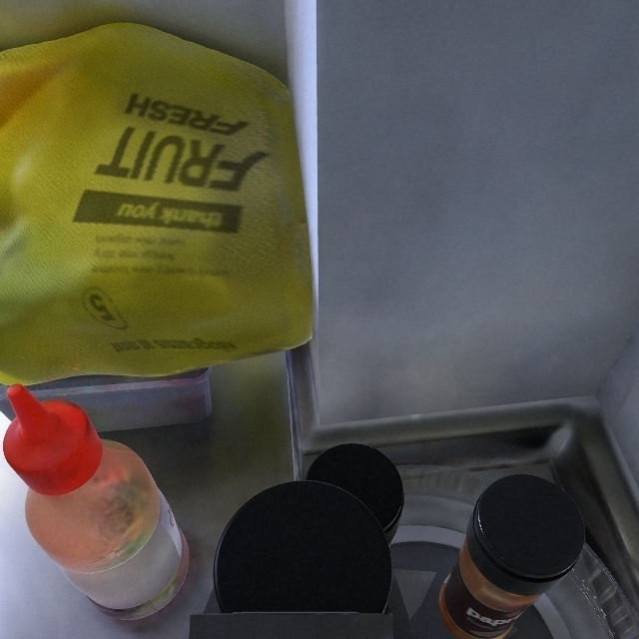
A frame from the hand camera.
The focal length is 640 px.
Operator: Judging from the image, how far is the surface at <378, 475> from the small orange spice jar located at <544, 520> (cm)?
Robot: 6.4
Operator: Compare the depth of the surface at <453, 408> and the surface at <347, 449>. Which is farther?
Robot: surface at <453, 408>
Operator: The small orange spice jar located at <544, 520> closer than 12cm to the lens? Write 1 for yes and 0 for no.
Robot: 0
Operator: What is the distance between the camera and the red capped sauce bottle located at <121, 540> (cm)?
Robot: 26.9
